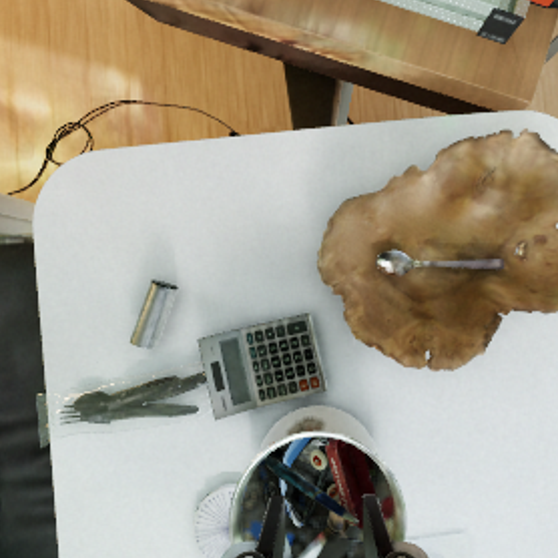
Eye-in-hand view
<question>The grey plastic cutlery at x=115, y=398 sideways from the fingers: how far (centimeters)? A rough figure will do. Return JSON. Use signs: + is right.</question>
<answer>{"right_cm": -26}</answer>
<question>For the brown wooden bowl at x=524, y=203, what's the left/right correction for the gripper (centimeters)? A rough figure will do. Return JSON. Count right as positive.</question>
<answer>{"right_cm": 24}</answer>
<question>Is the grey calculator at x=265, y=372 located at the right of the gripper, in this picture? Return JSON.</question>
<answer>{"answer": false}</answer>
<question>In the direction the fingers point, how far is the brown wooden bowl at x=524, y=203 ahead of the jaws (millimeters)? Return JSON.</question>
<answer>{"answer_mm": 211}</answer>
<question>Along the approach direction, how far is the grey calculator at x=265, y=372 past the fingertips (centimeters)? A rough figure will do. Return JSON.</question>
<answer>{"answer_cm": 25}</answer>
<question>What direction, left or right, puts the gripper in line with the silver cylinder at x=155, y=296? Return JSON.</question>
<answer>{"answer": "left"}</answer>
